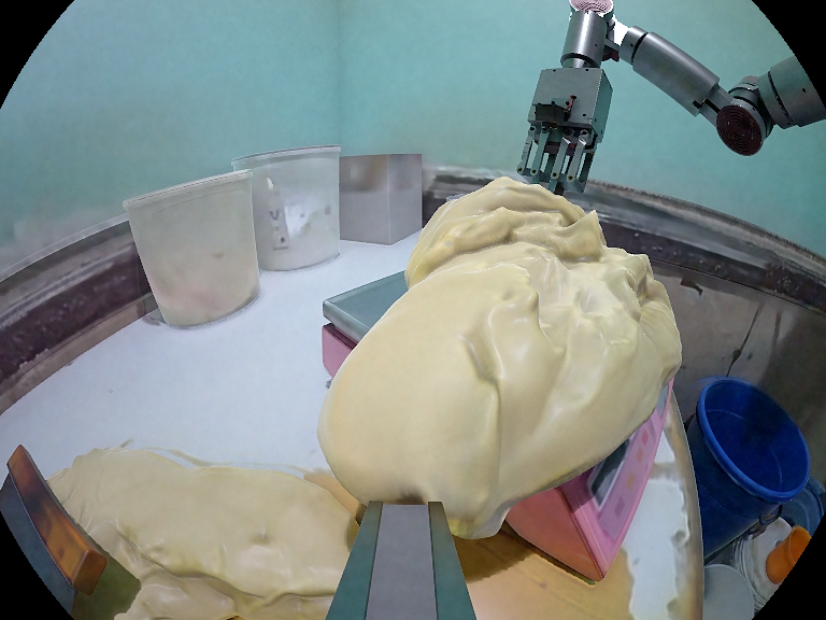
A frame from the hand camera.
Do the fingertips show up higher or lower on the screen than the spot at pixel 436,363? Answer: Lower
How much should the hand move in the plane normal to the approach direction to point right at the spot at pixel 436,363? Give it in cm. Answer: right: 1.0; up: 5.0
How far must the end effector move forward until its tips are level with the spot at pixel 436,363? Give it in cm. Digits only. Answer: 2.4
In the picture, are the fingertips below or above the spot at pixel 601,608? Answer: Above
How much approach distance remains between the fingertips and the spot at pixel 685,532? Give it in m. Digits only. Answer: 0.070
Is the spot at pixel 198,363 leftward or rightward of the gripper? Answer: left
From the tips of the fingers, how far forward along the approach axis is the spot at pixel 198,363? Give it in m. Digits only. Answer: 0.296
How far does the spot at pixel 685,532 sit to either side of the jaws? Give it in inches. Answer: right: 9.4
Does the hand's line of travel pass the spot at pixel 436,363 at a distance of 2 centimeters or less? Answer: No
